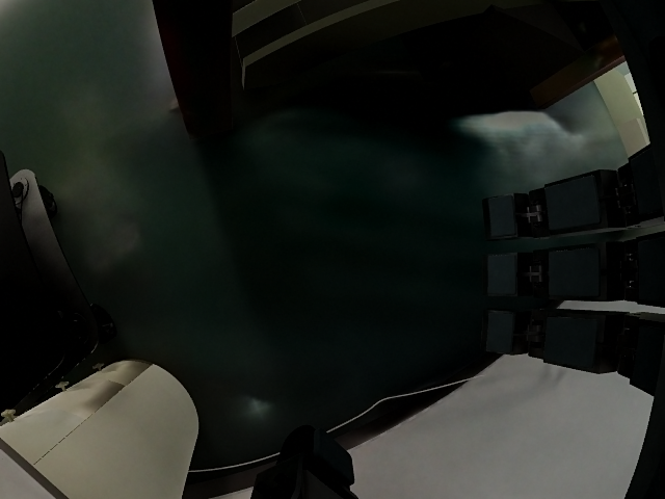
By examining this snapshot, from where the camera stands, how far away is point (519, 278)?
0.141 m

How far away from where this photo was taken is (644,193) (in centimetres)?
6.5

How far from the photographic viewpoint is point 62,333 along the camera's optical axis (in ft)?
1.417

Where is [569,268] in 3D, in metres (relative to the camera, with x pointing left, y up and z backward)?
(-0.112, -0.009, -0.110)

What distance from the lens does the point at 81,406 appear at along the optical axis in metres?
0.377

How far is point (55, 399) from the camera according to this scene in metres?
0.368

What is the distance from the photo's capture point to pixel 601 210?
0.094m

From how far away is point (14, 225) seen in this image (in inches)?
16.21

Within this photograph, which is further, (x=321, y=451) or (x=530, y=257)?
(x=530, y=257)

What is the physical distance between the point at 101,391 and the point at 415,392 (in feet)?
3.346

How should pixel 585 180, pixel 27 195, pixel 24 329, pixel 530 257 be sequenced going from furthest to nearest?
pixel 27 195 > pixel 24 329 > pixel 530 257 > pixel 585 180

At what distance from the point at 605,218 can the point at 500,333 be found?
8.2 centimetres

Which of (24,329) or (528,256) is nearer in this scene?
(528,256)

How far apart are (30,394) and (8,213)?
0.534 m

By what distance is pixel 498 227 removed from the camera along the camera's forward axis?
14.8 centimetres

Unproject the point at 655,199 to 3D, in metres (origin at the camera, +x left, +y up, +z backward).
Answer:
(-0.112, 0.017, -0.059)

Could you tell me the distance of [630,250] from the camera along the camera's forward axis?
0.083 m

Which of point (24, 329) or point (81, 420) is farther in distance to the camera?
point (24, 329)

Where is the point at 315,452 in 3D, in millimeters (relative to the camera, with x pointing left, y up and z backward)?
(6, -69, -86)

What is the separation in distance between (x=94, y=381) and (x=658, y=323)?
35.17 inches

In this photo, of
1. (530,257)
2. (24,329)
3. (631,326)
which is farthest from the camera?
(24,329)

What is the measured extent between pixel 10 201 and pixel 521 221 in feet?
3.023

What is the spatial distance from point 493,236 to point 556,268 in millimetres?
42
